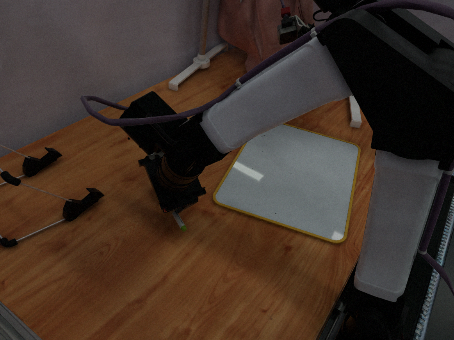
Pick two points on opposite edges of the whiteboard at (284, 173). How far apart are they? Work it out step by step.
True size ~ 28.1 cm
Edges: (235, 158), (353, 196)
Size in pixels = sqrt((353 - 235)**2 + (196 - 158)**2) = 124 px
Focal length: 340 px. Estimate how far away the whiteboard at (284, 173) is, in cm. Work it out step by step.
Depth = focal length * true size / size in pixels = 340 * 28.1 / 124 = 77.0 cm
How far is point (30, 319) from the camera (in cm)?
49.4
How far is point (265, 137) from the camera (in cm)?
87.3
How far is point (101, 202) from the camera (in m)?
0.667
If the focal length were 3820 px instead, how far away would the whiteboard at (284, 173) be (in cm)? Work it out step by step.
Depth = focal length * true size / size in pixels = 3820 * 28.1 / 124 = 865.7 cm
